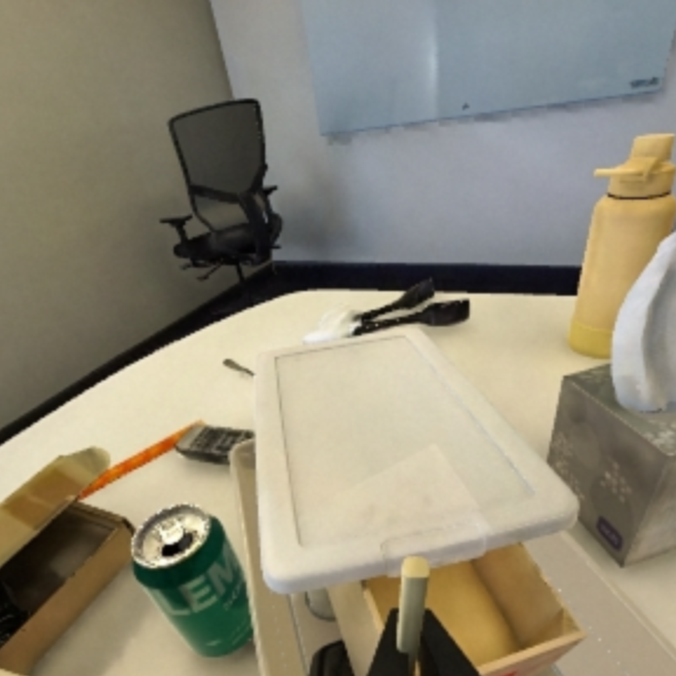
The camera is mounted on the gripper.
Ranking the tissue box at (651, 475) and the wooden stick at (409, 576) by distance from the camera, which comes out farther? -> The tissue box is farther.
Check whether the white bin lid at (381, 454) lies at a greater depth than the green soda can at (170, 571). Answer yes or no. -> Yes.
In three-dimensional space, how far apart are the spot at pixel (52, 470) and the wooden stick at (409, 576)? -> Roughly 39.4cm.
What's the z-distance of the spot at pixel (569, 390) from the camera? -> Roughly 35.7cm from the viewpoint.
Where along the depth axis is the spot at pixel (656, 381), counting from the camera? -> The depth is 31.0cm.
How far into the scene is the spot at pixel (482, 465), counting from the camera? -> The depth is 29.0cm.
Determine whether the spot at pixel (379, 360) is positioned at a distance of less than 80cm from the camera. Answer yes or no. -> Yes.
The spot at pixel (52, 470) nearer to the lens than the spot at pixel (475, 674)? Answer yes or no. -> No.
